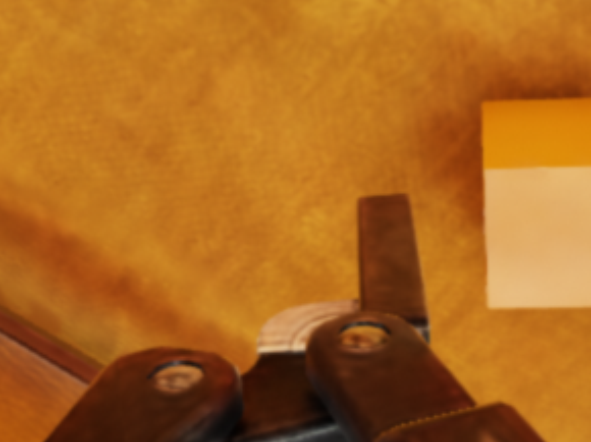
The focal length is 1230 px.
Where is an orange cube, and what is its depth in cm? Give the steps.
Location: (559, 239)
Endpoints: (567, 99), (570, 307)
Span in pixels = √((570 - 567)² + (307 - 99)²) = 208 px
Real span ≈ 3.4 cm
Depth = focal length × real span / span in pixels = 1230 × 3.4 / 208 = 20.1 cm
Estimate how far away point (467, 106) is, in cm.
20.8
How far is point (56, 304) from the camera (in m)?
0.24
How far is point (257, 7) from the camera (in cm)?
20.3
